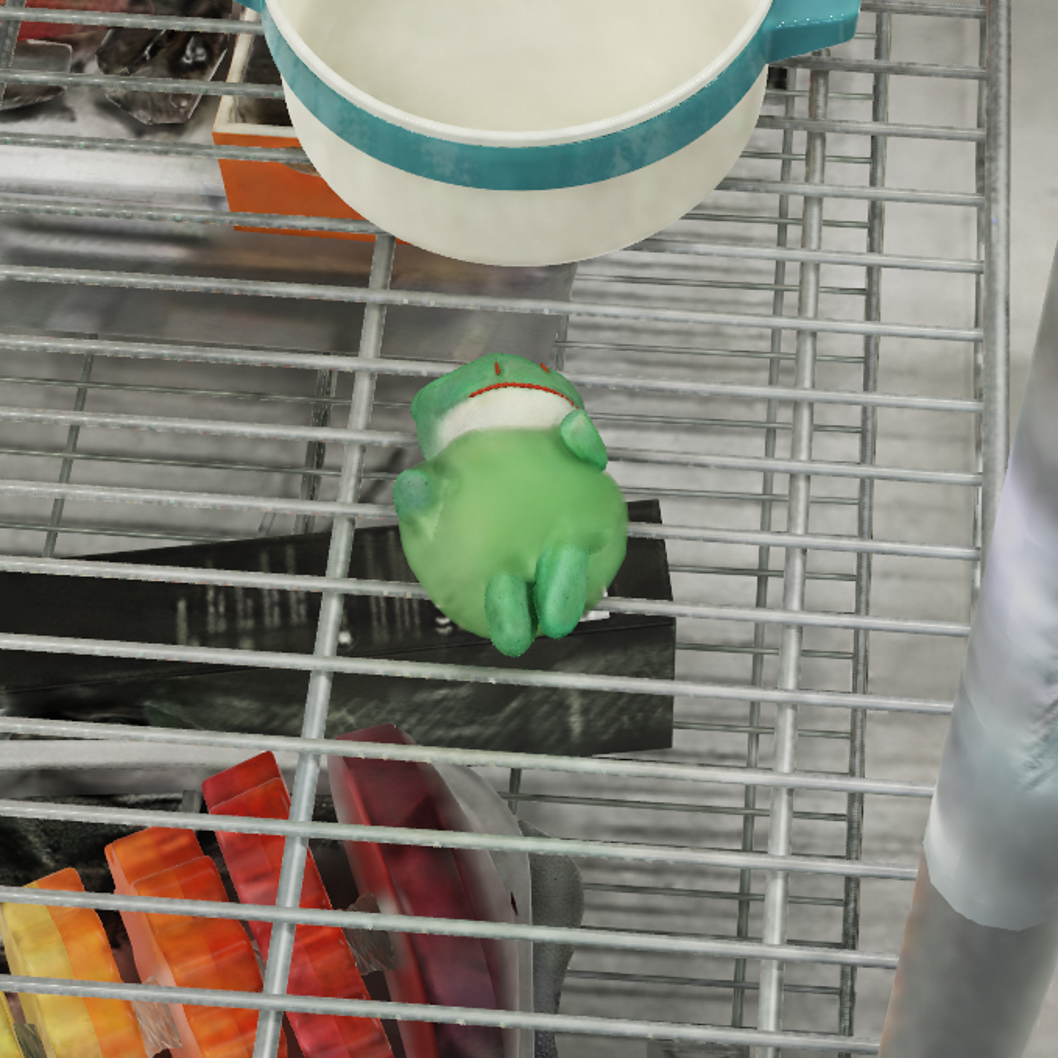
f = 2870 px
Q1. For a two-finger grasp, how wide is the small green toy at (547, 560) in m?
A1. 0.049 m

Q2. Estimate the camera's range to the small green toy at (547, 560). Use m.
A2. 0.618 m

